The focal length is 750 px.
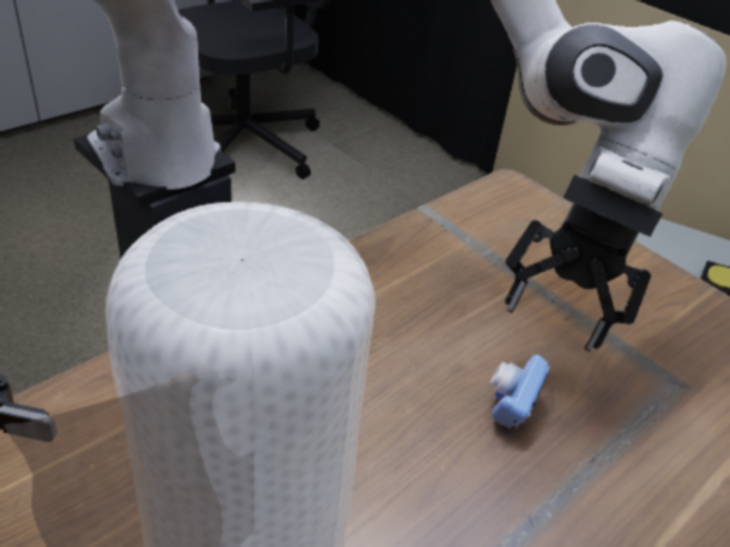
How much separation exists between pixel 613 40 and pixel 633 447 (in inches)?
17.41

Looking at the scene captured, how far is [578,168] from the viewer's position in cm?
254.0

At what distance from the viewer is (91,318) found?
2.142 m

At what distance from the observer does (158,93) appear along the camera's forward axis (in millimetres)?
1041

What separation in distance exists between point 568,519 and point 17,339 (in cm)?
173.7

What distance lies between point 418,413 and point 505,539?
17.1cm

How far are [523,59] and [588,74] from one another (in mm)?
139

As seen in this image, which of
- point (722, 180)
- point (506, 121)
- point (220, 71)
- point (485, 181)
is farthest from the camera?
point (506, 121)

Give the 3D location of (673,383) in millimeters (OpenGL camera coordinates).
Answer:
(381, -136, -924)

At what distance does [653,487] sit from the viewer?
802mm

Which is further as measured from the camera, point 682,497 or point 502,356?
point 502,356

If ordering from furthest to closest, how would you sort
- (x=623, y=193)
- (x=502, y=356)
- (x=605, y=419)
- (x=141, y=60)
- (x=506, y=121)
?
(x=506, y=121), (x=141, y=60), (x=502, y=356), (x=605, y=419), (x=623, y=193)

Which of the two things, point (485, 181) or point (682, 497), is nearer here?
point (682, 497)

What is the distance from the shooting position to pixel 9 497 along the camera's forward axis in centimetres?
72.6

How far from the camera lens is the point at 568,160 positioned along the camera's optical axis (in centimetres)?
255.7

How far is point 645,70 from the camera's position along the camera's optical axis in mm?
716

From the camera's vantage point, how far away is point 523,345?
0.953 metres

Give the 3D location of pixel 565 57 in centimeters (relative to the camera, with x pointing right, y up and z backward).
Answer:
(19.4, 20.9, -72.6)

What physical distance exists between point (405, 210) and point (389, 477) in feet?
6.465

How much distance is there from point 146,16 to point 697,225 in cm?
187.8

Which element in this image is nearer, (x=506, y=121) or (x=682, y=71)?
(x=682, y=71)

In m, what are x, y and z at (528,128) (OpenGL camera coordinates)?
(0.574, 0.509, -2.631)

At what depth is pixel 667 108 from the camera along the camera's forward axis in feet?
2.404
